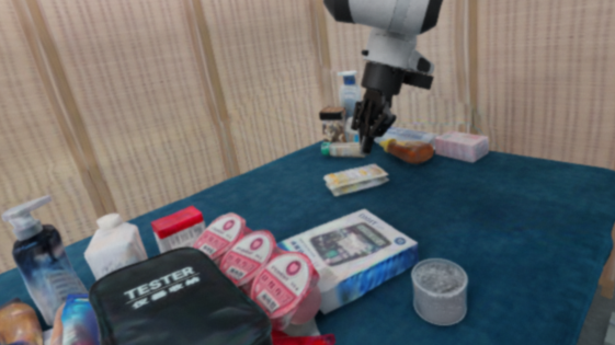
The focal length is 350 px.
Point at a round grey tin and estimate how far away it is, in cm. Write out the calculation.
Position in the image: (446, 313)
Edge pixels: (413, 304), (466, 308)
Apparent size = √((466 - 413)² + (308 - 304)²) = 53 px
Physical size ≈ 5.6 cm
Depth = focal length × physical size / apparent size = 350 × 5.6 / 53 = 37.0 cm
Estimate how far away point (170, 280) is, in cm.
38.4
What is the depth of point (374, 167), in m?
0.737
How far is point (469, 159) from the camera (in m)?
0.754
